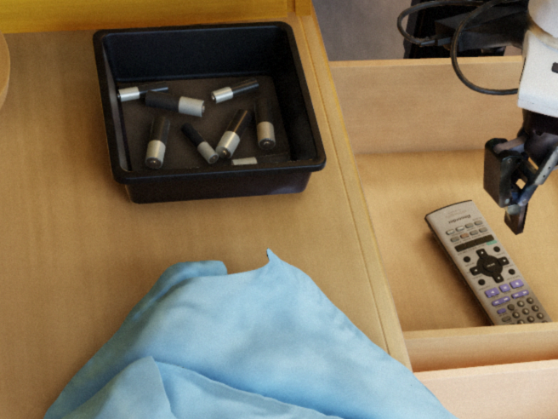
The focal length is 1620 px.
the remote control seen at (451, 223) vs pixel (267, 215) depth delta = 0.7 feet
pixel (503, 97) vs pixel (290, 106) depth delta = 0.7 feet
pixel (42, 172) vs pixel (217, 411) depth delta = 0.6 feet
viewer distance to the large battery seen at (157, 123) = 4.5 feet
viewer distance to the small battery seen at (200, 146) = 4.4 feet
